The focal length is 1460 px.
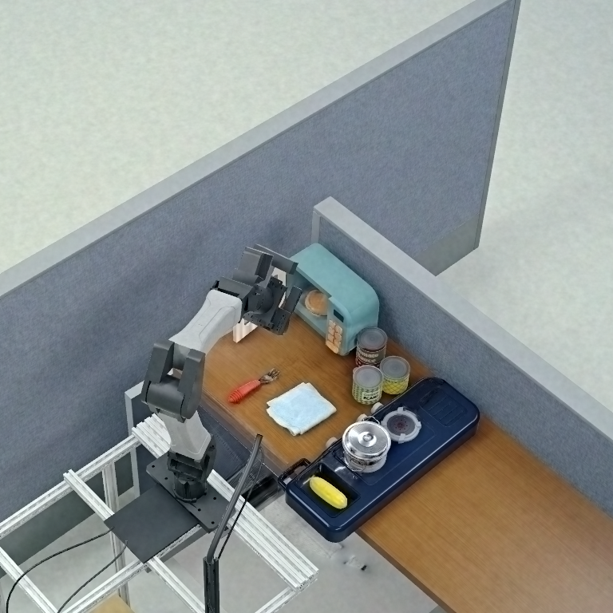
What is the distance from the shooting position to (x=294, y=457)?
2.97 meters

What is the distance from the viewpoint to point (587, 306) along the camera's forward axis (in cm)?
424.4

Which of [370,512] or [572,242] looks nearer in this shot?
[370,512]

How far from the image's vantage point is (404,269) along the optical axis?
3.04 meters

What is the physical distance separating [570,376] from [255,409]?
52.16 inches

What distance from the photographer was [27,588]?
8.987ft

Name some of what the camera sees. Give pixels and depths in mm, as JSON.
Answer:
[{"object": "yellow can", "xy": [401, 370], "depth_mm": 3063}, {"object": "silver pot lid", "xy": [365, 434], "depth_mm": 2892}, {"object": "red handled fork", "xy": [240, 393], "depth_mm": 3050}, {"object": "yellow food", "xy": [337, 501], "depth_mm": 2844}, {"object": "light blue cloth", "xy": [299, 416], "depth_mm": 3025}]

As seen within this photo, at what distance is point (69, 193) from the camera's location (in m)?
4.49

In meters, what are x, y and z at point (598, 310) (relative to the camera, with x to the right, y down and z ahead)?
(0.847, 0.013, 4.235)

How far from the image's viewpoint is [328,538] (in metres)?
2.83

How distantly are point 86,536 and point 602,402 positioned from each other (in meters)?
1.44

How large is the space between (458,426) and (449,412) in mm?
41

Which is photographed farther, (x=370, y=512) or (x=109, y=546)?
(x=109, y=546)

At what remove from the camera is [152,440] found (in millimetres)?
2977

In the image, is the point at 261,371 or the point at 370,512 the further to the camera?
the point at 261,371

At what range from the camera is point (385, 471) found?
2.90 meters

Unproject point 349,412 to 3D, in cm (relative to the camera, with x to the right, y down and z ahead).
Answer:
(8.9, 22.1, 304.9)

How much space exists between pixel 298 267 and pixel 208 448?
0.51 metres
